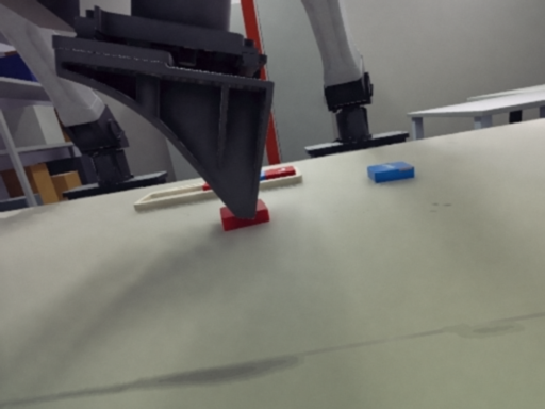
The surface at 378,254 and the off-white tray at 188,195: distance? Report lengths in cm. Number only. -> 21.6
How far is the surface at 60,87 from where the picture was taken? Report lengths in cm. Number only. -> 51.3
Compute the depth of the off-white tray at 188,195 in camera coordinates. Report lengths in cm. Number only. -> 31.1
